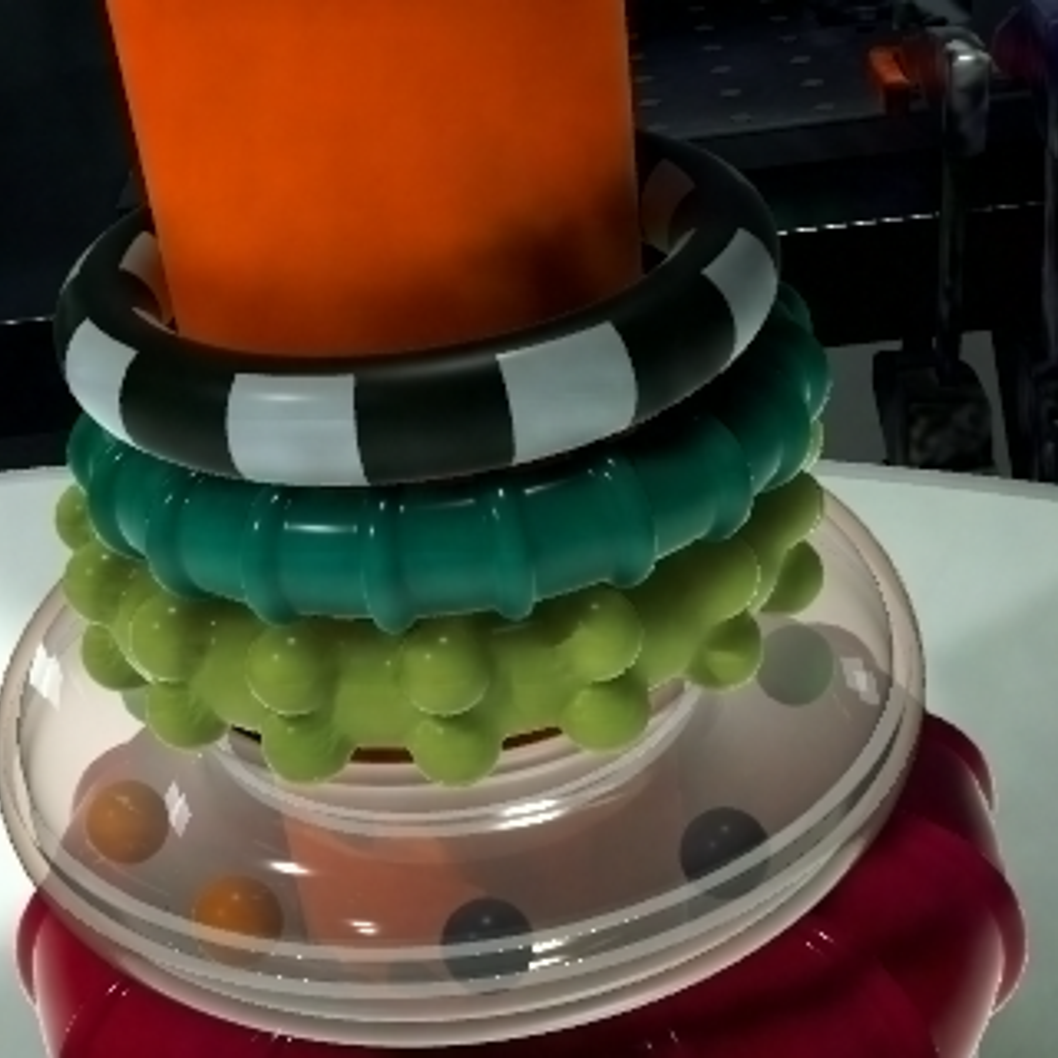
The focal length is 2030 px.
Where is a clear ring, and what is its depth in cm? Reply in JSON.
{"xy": [223, 884], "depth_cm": 15.2}
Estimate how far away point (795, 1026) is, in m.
0.162
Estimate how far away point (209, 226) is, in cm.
15.2
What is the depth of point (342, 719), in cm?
15.4
